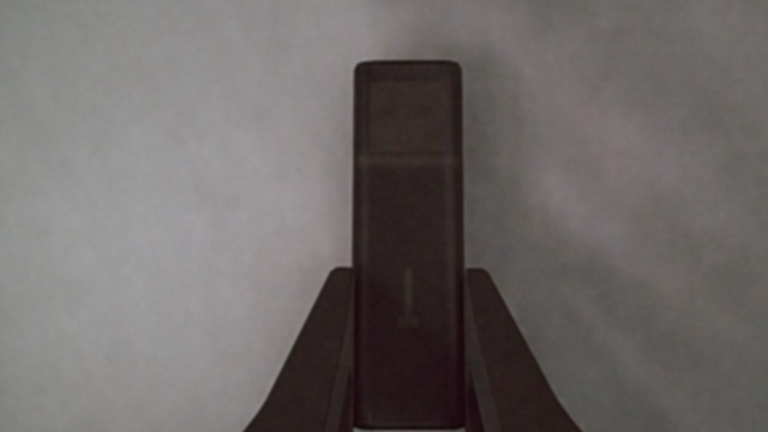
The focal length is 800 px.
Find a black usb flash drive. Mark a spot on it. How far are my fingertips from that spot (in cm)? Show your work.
Where the fingertips would meet: pixel (408, 290), depth ≈ 12.7 cm
Black usb flash drive: pixel (385, 235), depth ≈ 12.5 cm
Forward = object depth - fingertip depth = 12.5 - 12.7 = -0.2 cm
Right of the fingertips ≈ -0.4 cm
Down from the fingertips ≈ -0.9 cm
Straight-line distance = √(forward² + right² + down²) = √((-0.2)² + (-0.4)² + (-0.9)²) = 1.0 cm
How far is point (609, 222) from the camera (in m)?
0.168
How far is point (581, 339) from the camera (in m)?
0.166
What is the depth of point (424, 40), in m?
0.172
